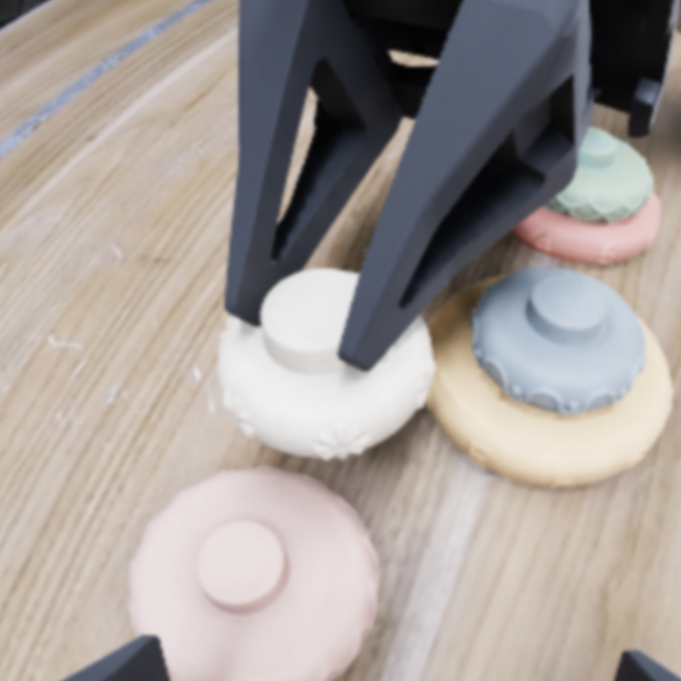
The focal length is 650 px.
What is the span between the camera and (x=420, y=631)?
17.4 centimetres

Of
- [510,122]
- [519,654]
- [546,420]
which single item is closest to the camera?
[510,122]

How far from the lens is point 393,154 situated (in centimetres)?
34.3

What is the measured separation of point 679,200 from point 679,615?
23.0cm

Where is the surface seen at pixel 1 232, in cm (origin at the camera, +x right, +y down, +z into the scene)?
(-19.1, -6.6, 33.0)

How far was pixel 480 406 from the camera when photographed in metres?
0.21

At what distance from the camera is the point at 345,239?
0.967 feet

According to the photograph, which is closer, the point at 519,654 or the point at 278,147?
the point at 278,147

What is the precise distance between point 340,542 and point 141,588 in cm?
6.1

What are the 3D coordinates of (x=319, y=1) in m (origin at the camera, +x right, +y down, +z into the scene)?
(-0.006, -0.072, 0.125)

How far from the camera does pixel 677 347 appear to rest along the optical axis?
24.1cm

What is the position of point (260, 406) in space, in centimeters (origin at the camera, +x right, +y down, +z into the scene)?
(-1.7, 1.4, 13.9)

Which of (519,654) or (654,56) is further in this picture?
(519,654)

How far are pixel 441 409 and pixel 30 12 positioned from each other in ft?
2.37

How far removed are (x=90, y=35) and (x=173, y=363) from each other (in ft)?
1.47

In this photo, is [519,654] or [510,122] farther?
[519,654]

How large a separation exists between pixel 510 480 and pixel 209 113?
302mm

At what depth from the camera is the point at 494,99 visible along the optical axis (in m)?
0.11

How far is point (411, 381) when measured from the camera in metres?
0.14

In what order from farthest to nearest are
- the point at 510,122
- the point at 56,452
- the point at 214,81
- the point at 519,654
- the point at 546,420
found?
the point at 214,81
the point at 56,452
the point at 546,420
the point at 519,654
the point at 510,122

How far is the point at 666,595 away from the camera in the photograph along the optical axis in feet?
0.57

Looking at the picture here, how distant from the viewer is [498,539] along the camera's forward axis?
7.55 inches

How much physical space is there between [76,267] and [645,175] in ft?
0.88
